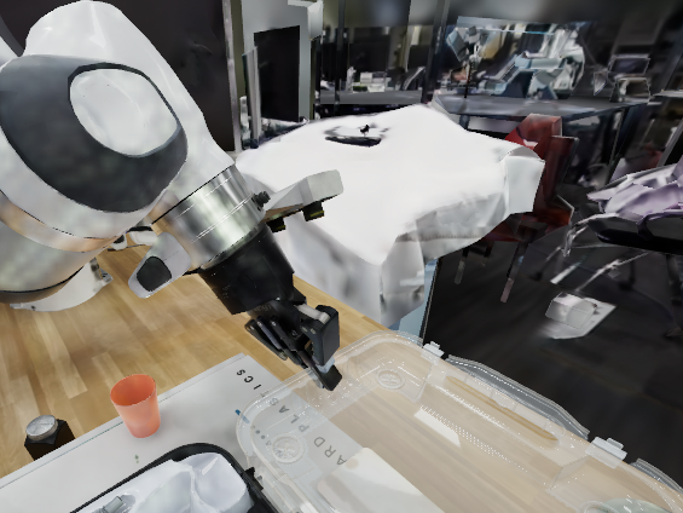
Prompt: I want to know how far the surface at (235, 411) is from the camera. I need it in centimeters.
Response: 34.3

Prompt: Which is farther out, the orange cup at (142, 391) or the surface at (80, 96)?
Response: orange cup at (142, 391)

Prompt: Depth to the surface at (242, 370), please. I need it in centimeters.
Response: 39.9

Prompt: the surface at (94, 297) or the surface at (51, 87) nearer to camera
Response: surface at (51, 87)

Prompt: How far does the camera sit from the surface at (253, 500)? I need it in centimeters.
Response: 23.7

